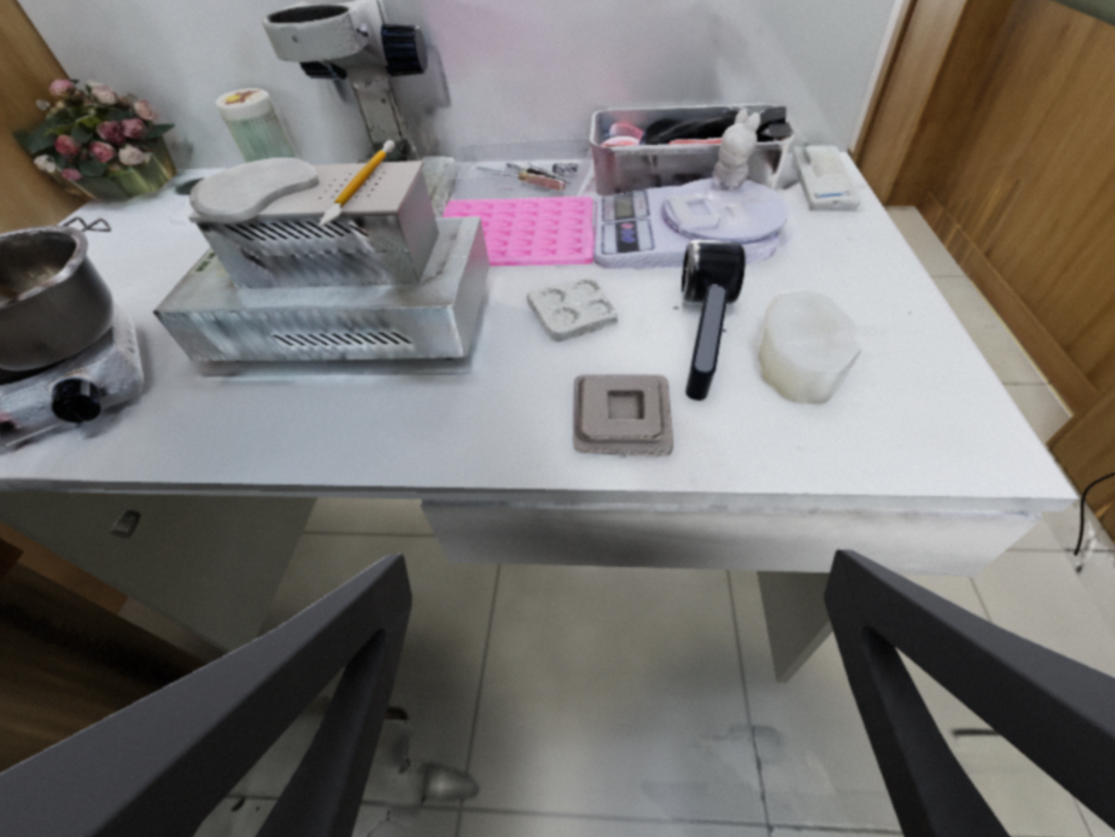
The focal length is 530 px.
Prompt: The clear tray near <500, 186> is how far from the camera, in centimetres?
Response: It's roughly 67.9 cm from the lens.

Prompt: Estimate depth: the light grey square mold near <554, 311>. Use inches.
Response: It's 20.5 in away.

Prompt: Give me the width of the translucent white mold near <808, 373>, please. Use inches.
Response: About 3.2 in across.

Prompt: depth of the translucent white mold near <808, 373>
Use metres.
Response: 0.419 m from the camera.

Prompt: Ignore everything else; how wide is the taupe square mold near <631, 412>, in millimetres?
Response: It measures about 80 mm.

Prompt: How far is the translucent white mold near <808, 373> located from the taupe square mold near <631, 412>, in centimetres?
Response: Around 14.3 cm.

